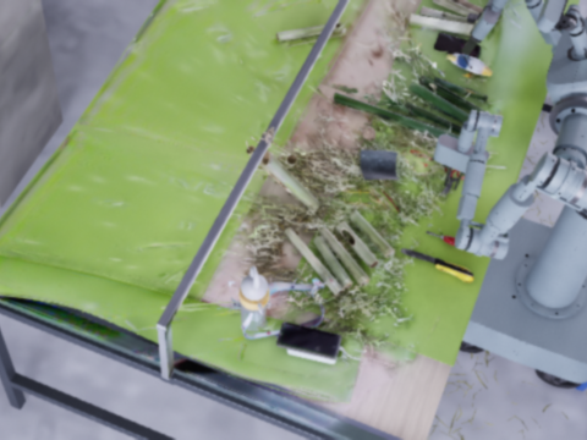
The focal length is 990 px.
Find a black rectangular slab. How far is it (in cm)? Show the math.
Position in the image: (329, 340)
Opposite edges: (278, 333), (339, 348)
Size in the image = √((339 − 278)² + (348 − 333)²) = 63 px
True size ≈ 17.4 cm
Depth = focal length × true size ÷ size in the image = 990 × 17.4 ÷ 63 = 273.4 cm
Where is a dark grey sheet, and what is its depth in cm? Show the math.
Position in the image: (374, 166)
Opposite edges: (360, 165), (396, 164)
Size in the image = √((396 − 360)² + (165 − 164)²) = 36 px
True size ≈ 11.4 cm
Depth = focal length × true size ÷ size in the image = 990 × 11.4 ÷ 36 = 313.5 cm
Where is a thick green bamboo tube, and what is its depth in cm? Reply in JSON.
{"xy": [437, 102], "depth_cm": 331.0}
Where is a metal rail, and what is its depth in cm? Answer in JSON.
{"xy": [204, 251], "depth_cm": 259.9}
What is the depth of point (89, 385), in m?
3.481
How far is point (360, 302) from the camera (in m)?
2.859
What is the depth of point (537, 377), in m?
3.635
